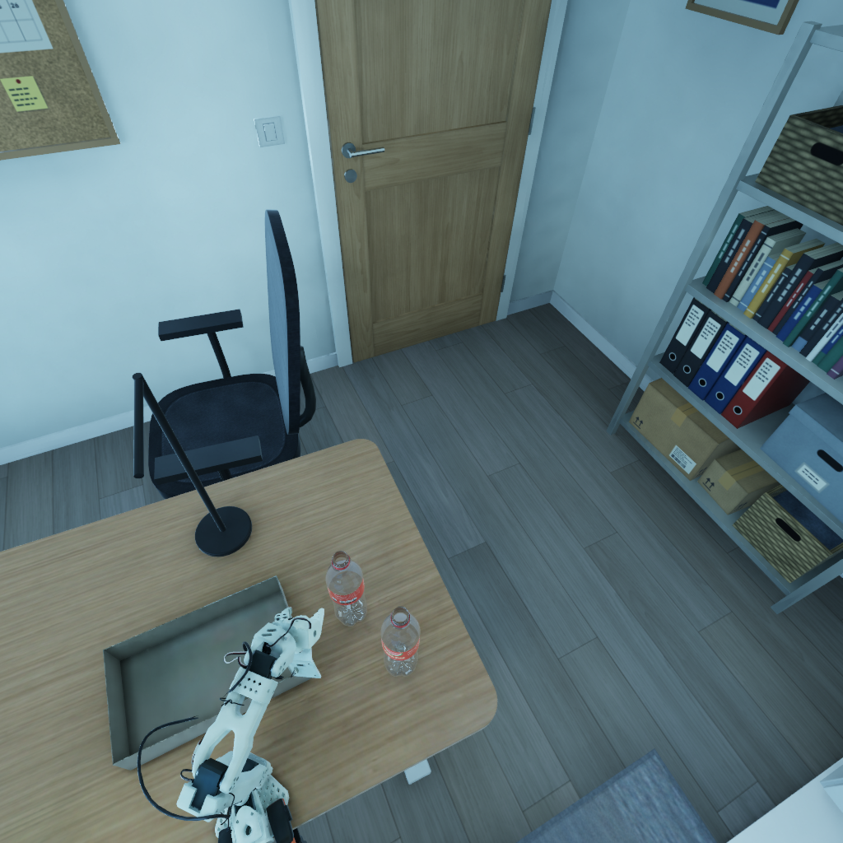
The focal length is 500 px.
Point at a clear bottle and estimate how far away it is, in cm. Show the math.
Location: (350, 608)
Edges: (328, 592), (364, 583)
Apparent size = sqrt((364 - 328)**2 + (592 - 583)**2) = 37 px
Actual size ~ 6.2 cm
Distance from the camera = focal length * actual size / apparent size = 500 * 6.2 / 37 = 83.8 cm
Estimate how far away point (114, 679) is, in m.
0.877
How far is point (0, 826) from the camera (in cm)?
77.0
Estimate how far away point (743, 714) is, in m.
1.557
